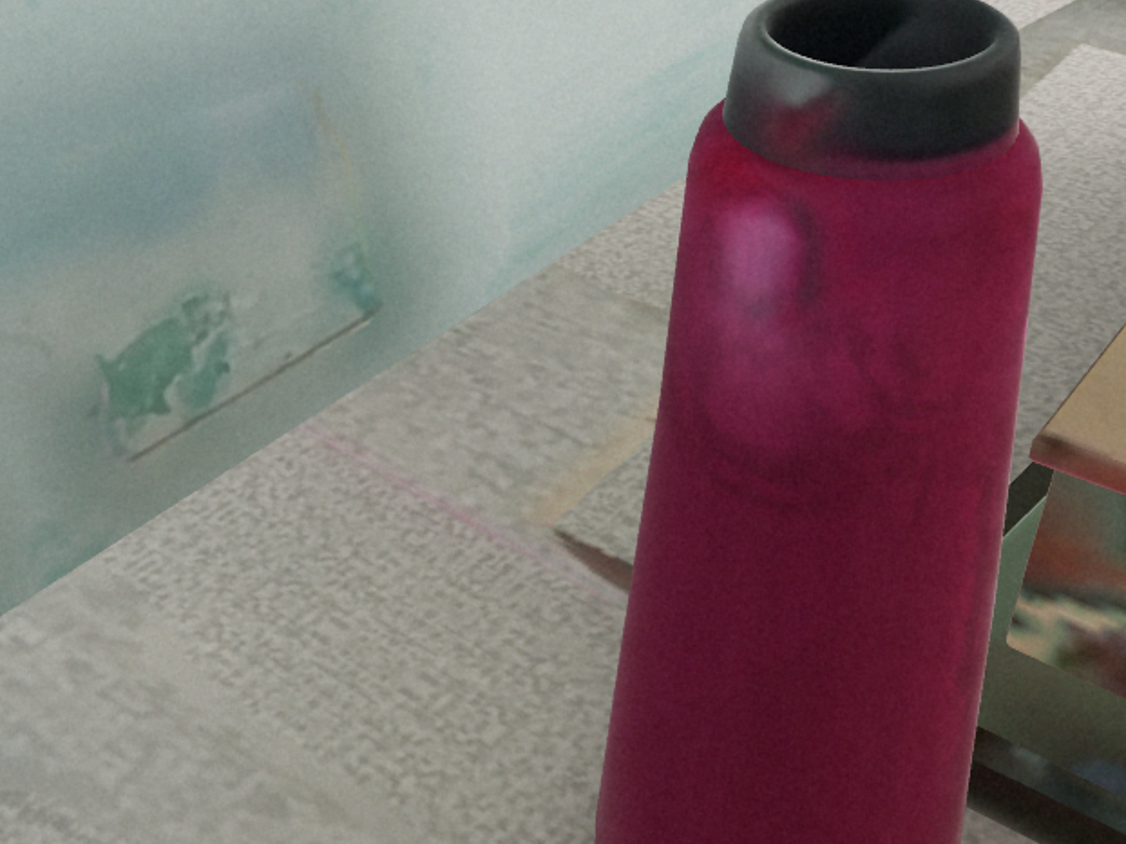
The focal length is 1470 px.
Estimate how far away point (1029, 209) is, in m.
0.189
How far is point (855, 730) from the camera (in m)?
0.229
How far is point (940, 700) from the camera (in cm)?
23.2
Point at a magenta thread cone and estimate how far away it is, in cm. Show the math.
Pixel: (793, 660)
Edge pixels: (648, 469), (1004, 519)
Size in the image = sqrt((1004 - 648)**2 + (519 - 469)**2) = 359 px
Real size ~ 5.3 cm
Distance = focal length * real size / size in the image = 1470 * 5.3 / 359 = 21.7 cm
